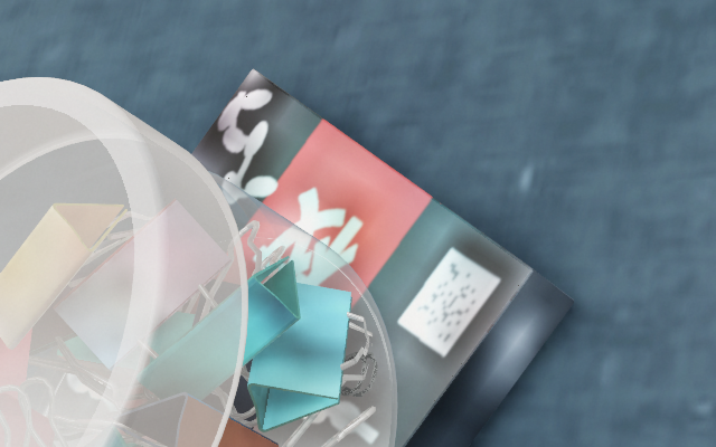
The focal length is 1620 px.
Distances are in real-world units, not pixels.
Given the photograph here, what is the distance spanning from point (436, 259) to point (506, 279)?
1.7 cm

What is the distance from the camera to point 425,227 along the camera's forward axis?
318 mm

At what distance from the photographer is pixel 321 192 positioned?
33.7 centimetres

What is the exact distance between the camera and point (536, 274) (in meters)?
0.300

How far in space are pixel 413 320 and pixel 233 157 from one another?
68 mm

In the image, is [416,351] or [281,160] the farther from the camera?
[281,160]

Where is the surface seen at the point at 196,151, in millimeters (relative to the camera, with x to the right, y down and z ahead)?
(-36, -16, 364)

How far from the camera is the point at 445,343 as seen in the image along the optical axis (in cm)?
30.4

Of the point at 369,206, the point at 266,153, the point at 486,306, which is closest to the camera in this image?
the point at 486,306

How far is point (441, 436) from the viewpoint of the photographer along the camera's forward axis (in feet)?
1.002

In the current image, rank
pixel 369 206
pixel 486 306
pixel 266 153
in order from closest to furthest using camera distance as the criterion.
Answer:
pixel 486 306 → pixel 369 206 → pixel 266 153

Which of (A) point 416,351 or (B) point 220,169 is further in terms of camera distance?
(B) point 220,169

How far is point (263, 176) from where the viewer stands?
0.349m

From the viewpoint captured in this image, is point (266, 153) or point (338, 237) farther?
point (266, 153)

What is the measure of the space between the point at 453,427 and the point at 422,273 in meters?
0.030

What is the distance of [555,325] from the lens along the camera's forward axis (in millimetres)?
311

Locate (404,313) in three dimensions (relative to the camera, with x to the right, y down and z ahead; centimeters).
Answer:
(0.9, 1.7, 31.2)

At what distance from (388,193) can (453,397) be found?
0.047 m

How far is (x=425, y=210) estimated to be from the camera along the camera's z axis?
319mm

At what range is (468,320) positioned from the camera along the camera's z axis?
30.3cm

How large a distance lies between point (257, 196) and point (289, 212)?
11mm

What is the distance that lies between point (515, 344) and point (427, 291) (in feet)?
0.065

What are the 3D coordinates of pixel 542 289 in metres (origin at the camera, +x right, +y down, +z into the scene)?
(0.034, 0.012, 0.303)
